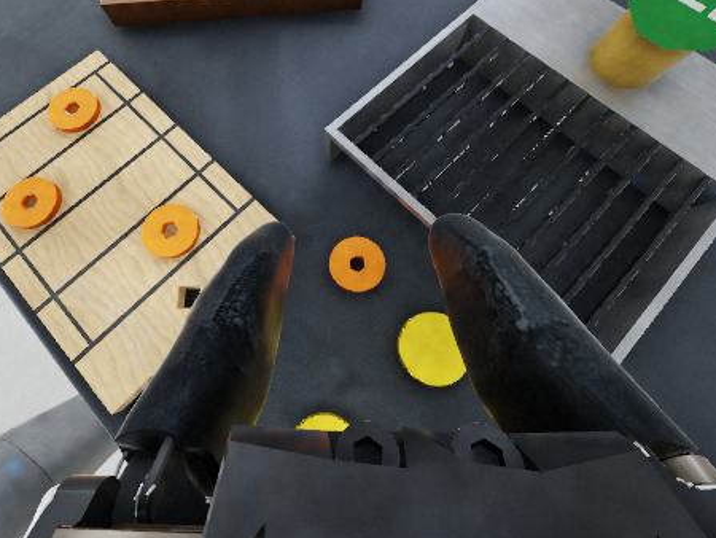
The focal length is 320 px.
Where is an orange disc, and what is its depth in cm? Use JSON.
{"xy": [350, 244], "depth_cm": 15.0}
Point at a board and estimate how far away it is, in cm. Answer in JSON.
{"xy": [58, 272], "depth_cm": 14.5}
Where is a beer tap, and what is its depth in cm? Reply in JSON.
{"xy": [509, 37], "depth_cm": 15.5}
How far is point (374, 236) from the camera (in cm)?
15.5
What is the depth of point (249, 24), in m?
0.19
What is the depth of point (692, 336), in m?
0.14
